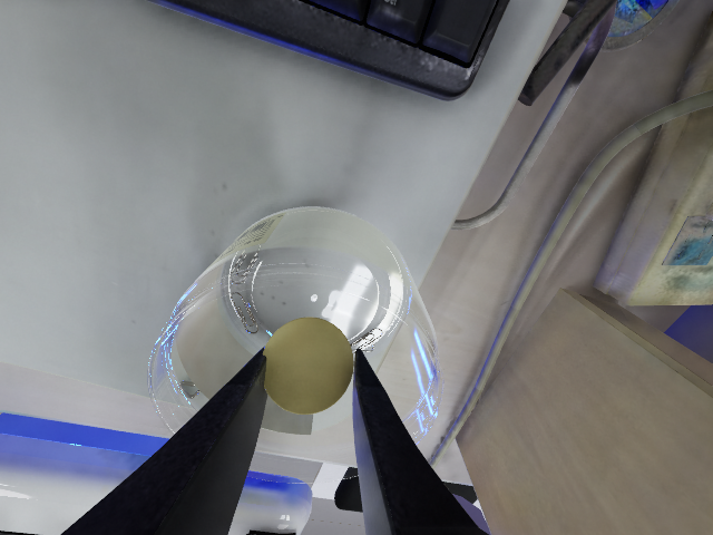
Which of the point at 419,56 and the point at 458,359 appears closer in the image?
the point at 419,56

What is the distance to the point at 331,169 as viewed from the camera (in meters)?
0.126

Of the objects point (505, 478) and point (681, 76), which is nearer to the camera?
point (681, 76)

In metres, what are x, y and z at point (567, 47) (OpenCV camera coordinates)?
(0.084, -0.088, 0.112)

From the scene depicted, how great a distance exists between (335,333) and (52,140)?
0.472ft

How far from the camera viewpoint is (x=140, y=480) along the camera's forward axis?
55 millimetres

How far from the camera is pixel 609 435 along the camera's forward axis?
173 millimetres

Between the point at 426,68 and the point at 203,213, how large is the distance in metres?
0.112

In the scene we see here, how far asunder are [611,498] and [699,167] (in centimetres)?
20.0

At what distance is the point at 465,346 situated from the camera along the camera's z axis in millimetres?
255

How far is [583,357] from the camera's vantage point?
0.655 ft

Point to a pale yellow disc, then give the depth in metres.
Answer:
(306, 343), 0.097 metres

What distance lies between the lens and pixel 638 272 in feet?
0.636

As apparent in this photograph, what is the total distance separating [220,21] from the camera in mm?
92

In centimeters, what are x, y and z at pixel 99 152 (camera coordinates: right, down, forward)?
(-11.0, -5.0, 12.0)

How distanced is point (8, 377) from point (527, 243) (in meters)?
0.459

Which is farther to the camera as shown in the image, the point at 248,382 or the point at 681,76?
the point at 681,76

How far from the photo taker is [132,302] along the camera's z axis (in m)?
0.154
